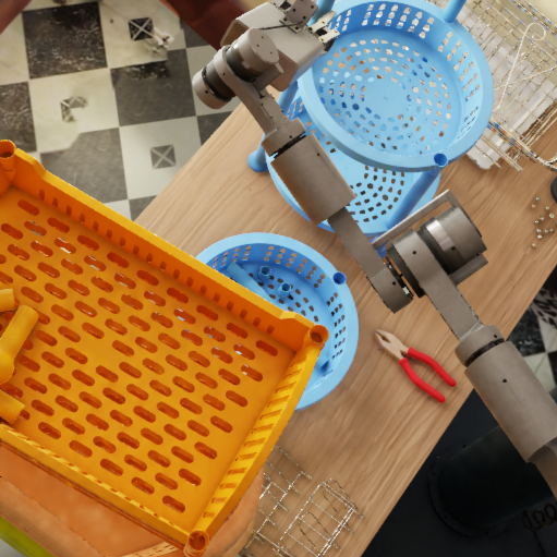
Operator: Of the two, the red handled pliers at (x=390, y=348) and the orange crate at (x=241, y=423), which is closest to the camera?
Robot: Between the red handled pliers at (x=390, y=348) and the orange crate at (x=241, y=423), the one more in the foreground is the orange crate.
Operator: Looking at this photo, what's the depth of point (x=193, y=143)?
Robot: Point (x=193, y=143) lies at roughly 2.78 m from the camera.
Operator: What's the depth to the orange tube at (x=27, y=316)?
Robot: The orange tube at (x=27, y=316) has a depth from the camera of 1.37 m.
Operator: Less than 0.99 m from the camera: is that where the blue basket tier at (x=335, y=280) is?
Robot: no
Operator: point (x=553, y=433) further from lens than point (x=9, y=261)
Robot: no
